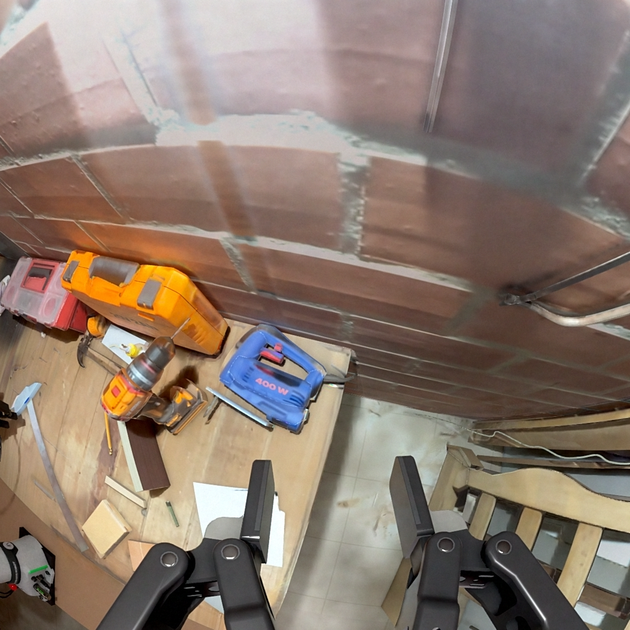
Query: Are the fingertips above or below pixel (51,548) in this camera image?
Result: above
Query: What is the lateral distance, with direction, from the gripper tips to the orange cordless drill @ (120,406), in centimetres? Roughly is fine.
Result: 31 to the left
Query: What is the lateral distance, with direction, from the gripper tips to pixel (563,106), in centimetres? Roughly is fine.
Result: 13 to the right
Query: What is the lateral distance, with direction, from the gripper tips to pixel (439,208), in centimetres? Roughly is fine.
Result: 9 to the right
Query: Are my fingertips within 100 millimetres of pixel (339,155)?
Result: no
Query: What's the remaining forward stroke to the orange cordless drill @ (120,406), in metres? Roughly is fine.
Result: 0.24
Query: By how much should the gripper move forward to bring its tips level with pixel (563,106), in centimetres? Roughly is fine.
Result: 5
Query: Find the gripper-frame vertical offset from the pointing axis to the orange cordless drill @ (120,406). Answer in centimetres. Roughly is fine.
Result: 18 down
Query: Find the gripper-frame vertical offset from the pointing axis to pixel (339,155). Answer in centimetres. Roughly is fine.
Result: 13 up
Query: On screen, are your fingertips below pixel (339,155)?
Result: yes
